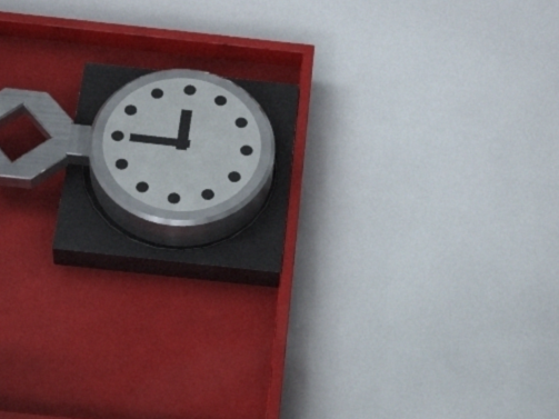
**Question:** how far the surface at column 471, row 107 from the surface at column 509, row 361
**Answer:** ~3.0 inches

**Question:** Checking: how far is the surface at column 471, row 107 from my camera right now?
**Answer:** 18.6 inches from the camera.

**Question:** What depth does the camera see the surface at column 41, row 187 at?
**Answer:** The depth is 17.4 inches.

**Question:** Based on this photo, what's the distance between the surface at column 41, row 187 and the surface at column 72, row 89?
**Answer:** Straight line: 1.2 inches.

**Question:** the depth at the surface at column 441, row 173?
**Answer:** I'd estimate 18.1 inches.

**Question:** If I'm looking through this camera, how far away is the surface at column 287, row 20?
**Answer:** Close to 19.0 inches.

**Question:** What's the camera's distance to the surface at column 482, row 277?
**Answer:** I'd say 17.5 inches.

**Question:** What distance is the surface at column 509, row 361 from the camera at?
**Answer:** It's 17.1 inches away.

